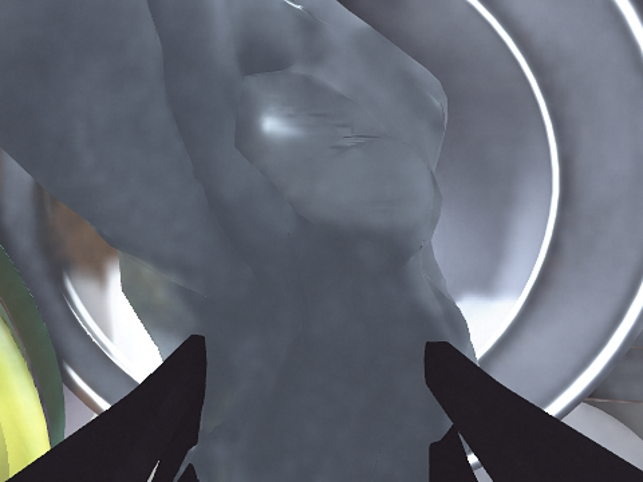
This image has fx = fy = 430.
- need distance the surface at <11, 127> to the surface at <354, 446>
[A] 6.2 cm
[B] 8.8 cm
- B
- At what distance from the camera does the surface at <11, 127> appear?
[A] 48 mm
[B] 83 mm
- A
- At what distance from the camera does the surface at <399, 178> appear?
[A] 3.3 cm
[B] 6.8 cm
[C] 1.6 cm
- B
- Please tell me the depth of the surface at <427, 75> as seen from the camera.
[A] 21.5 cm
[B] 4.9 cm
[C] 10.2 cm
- C
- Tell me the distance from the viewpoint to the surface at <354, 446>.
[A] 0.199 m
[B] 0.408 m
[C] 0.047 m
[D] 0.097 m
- D
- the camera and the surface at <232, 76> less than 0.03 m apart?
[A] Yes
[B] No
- B
